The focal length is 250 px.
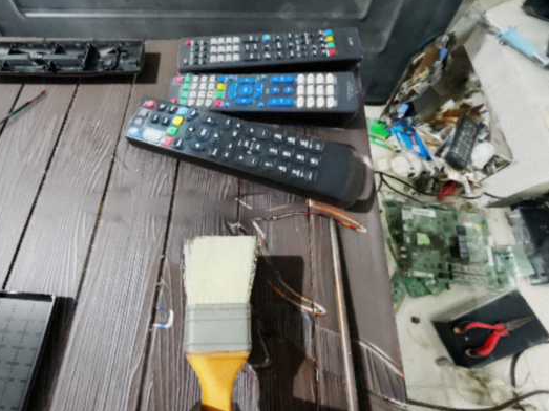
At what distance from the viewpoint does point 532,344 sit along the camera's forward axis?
0.519 meters

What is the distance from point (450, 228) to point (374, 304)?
508 millimetres

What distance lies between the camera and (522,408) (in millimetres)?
503

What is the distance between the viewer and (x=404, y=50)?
2.008 ft

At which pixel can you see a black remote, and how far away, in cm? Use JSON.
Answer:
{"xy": [225, 135], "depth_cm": 20.1}

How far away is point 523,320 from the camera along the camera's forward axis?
0.526 meters

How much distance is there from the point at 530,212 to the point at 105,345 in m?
0.833

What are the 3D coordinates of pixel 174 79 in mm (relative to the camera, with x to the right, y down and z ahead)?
(-100, -123, 231)

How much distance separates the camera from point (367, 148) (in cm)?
23.6

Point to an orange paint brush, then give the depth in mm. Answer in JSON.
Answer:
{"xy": [222, 347], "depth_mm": 125}

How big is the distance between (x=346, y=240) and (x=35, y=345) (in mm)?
228

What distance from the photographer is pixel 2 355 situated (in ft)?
0.423

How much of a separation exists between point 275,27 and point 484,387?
0.784 metres

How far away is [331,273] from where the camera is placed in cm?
19.0

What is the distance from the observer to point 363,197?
21.8 cm

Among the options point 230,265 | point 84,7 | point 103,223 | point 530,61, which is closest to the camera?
point 230,265

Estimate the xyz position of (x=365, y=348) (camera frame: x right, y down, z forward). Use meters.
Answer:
(0.058, 0.097, 0.175)

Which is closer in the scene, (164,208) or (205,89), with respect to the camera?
(164,208)

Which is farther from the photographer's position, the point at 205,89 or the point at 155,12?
the point at 155,12
